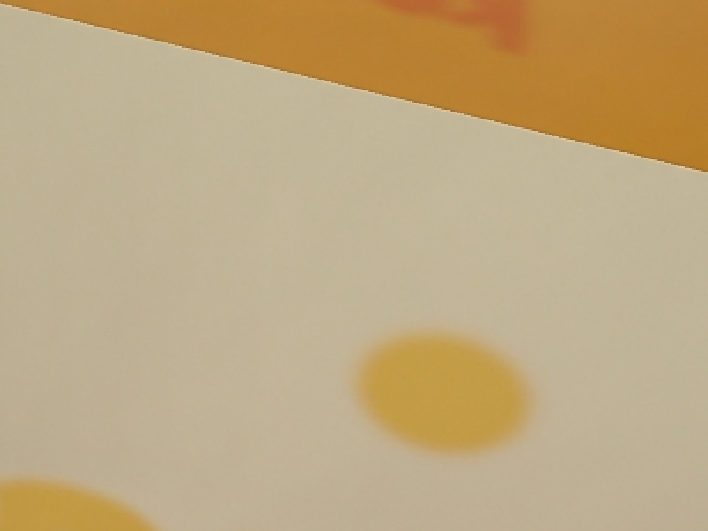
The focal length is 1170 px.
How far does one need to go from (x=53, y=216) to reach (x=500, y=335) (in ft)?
0.092

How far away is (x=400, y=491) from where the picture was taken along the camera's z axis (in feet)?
0.262

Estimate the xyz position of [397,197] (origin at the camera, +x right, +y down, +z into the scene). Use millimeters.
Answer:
(2, -4, 66)

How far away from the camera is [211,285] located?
0.072 metres

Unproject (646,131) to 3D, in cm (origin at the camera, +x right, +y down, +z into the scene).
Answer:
(1.6, -0.7, 6.5)

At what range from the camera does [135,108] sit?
65 mm

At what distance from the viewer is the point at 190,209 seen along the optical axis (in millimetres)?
69

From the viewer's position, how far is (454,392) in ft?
0.243

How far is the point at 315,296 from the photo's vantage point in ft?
0.234

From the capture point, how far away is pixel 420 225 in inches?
2.64

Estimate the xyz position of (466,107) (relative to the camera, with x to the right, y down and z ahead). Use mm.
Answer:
(6, -8, 63)

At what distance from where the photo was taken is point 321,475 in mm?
80

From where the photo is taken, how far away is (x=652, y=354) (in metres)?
0.070
